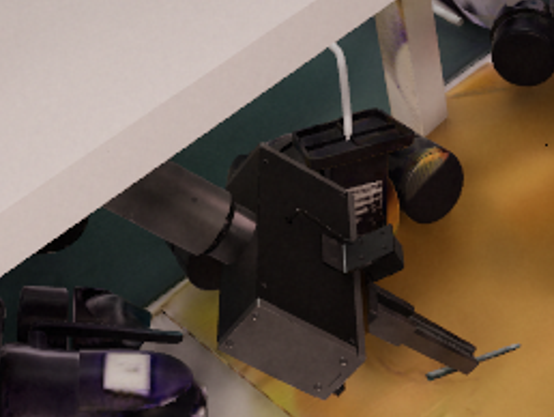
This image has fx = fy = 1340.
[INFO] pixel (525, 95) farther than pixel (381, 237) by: 0.397 metres
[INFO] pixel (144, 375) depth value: 0.934 metres
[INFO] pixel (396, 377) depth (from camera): 1.003 metres
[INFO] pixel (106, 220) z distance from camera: 1.220 metres
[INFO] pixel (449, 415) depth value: 0.965 metres
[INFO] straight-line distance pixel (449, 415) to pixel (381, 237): 0.197 metres
